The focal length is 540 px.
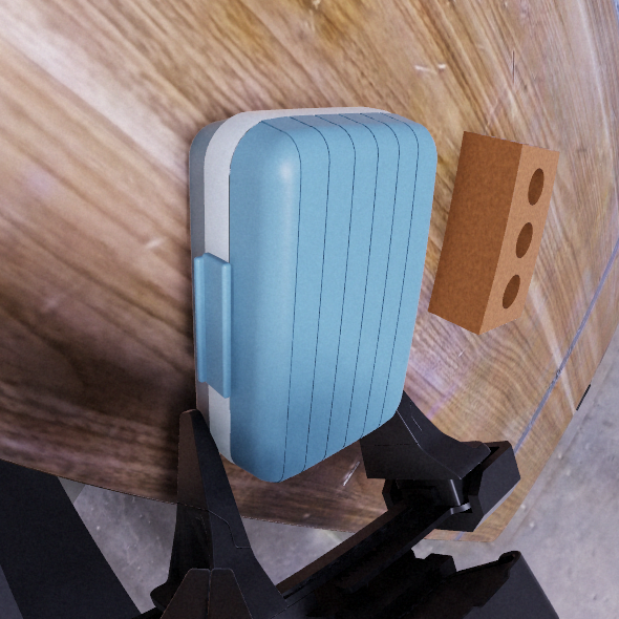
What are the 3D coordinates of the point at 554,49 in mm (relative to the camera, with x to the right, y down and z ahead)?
(165, -165, 298)

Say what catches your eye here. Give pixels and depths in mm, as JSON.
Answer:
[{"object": "brown brick", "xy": [505, 203], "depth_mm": 244}, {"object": "light blue hinged box", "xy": [280, 372], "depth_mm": 150}]

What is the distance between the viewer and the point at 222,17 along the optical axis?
0.14m

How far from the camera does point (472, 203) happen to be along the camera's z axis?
0.26 m

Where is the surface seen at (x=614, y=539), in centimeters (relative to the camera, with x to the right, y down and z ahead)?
(44.9, 33.6, 64.9)

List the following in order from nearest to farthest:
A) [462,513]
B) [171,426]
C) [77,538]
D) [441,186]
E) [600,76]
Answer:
[171,426], [462,513], [441,186], [600,76], [77,538]

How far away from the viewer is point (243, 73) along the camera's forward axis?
6.21 inches

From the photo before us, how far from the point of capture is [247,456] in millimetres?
168

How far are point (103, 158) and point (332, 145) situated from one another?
0.06 metres

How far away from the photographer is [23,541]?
0.44 m

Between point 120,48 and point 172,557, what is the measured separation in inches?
7.03

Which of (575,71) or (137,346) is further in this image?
(575,71)

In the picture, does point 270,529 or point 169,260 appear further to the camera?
point 270,529

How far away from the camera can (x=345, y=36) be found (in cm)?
18.0

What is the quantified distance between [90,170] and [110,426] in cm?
8.9

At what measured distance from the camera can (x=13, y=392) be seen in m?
0.14

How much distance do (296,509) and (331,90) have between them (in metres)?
0.21

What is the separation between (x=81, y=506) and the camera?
1.23 meters
